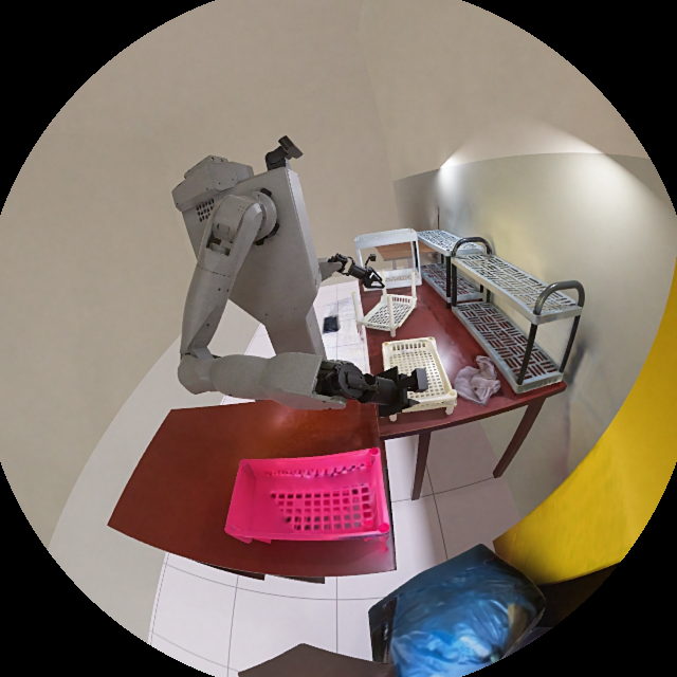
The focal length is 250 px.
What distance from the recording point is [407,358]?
852mm

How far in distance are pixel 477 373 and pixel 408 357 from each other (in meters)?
0.243

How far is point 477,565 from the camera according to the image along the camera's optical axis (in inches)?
20.31

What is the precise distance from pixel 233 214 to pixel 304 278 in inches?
12.54

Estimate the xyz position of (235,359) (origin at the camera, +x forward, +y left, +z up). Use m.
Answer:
(0.531, 0.235, -0.047)

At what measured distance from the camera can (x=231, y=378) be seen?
0.506 meters

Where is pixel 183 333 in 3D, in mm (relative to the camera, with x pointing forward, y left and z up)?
(572, 412, 13)

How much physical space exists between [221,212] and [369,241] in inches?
38.49

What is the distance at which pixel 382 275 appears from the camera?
3.895ft

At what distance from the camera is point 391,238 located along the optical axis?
4.249 ft

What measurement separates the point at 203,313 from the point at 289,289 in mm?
304

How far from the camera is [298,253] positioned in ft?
2.356

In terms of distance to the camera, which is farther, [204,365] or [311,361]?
[204,365]

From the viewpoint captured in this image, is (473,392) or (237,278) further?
(237,278)

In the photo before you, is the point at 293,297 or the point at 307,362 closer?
the point at 307,362

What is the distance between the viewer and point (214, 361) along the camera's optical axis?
56.3 centimetres

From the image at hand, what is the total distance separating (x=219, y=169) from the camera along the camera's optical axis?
21.78 inches
